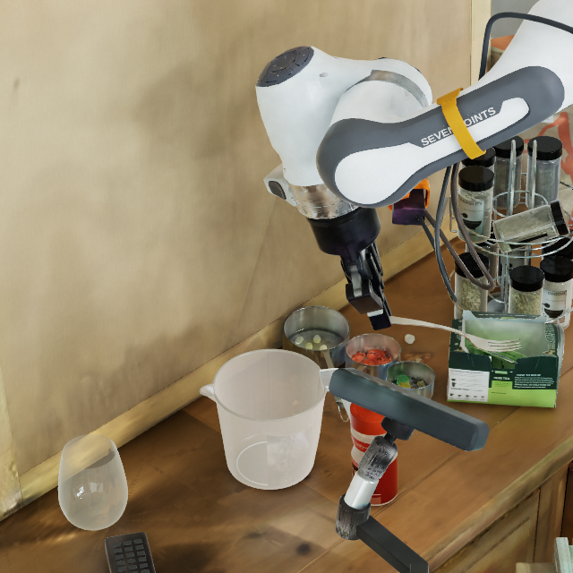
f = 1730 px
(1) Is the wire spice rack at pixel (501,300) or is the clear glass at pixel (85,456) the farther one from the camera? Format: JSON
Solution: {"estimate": "wire spice rack"}
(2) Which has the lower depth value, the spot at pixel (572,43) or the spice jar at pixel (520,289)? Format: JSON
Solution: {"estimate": "spot at pixel (572,43)"}
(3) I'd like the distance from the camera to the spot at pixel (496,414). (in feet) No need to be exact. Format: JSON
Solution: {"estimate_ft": 7}
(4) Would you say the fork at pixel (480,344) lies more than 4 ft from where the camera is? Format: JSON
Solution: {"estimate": true}
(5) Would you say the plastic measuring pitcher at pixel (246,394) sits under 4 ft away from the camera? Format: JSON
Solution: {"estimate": false}
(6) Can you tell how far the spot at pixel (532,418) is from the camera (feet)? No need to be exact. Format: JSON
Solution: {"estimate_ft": 7}
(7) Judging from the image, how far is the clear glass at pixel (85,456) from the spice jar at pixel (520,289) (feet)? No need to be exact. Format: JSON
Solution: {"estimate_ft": 2}
